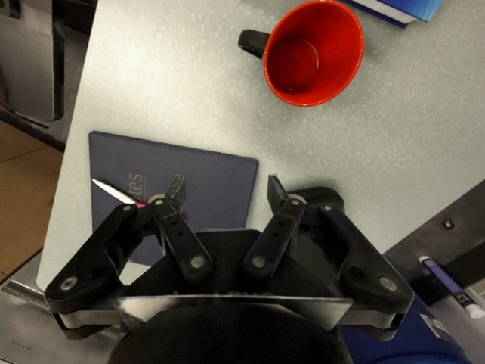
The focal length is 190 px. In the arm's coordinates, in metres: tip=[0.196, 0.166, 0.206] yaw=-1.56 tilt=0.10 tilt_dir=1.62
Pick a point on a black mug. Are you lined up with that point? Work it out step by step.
Black mug: at (309, 76)
Going straight down, the gripper lands at: (234, 139)
Error right in the picture ≈ 0.098 m
Error up in the picture ≈ 0.091 m
Picture right, in the arm's axes = (cos(yaw), sin(yaw)) = (cos(-1.56), sin(-1.56)) = (0.011, -1.000)
Picture up, in the arm's axes = (-sin(yaw), cos(yaw)) = (1.000, 0.011)
Move = error right · picture right + error up · picture up = 0.098 · (0.011, -1.000) + 0.091 · (1.000, 0.011) = (0.092, -0.097) m
Target = tip + move = (0.196, 0.166) + (0.092, -0.097) = (0.288, 0.069) m
Distance to move = √(0.092² + (-0.097)²) = 0.134 m
Lined up (within 0.02 m)? 0.134 ≥ 0.02, so no
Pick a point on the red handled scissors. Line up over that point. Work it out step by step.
Red handled scissors: at (124, 197)
Going straight down, the gripper lands at: (234, 139)
Error right in the picture ≈ -0.192 m
Error up in the picture ≈ -0.106 m
Picture right, in the arm's axes = (cos(yaw), sin(yaw)) = (cos(-1.56), sin(-1.56)) = (0.011, -1.000)
Picture up, in the arm's axes = (-sin(yaw), cos(yaw)) = (1.000, 0.011)
Move = error right · picture right + error up · picture up = -0.192 · (0.011, -1.000) + (-0.106) · (1.000, 0.011) = (-0.108, 0.191) m
Target = tip + move = (0.196, 0.166) + (-0.108, 0.191) = (0.088, 0.357) m
Distance to move = √((-0.108)² + 0.191²) = 0.219 m
Lined up already (within 0.02 m)? 0.219 ≥ 0.02, so no
